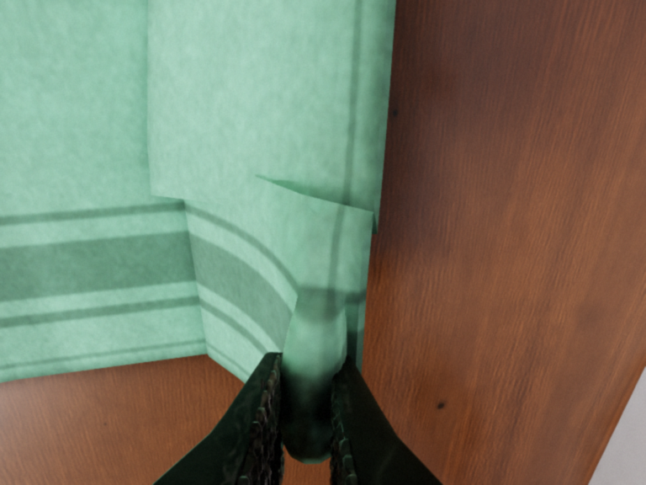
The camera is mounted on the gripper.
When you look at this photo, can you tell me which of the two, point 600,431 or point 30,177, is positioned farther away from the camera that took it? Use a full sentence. In this photo, of point 600,431 and point 30,177, the more distant one is point 600,431.
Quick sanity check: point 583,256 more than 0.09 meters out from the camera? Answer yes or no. Yes.
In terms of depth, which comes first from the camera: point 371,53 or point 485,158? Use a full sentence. The nearer to the camera, of point 371,53 and point 485,158, is point 371,53.
